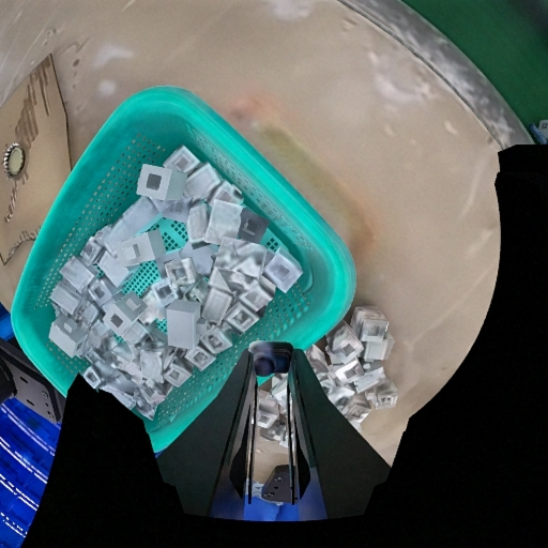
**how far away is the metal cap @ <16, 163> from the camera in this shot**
About 153 millimeters.

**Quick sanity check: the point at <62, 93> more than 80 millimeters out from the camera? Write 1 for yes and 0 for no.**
1

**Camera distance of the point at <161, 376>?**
About 168 millimeters.

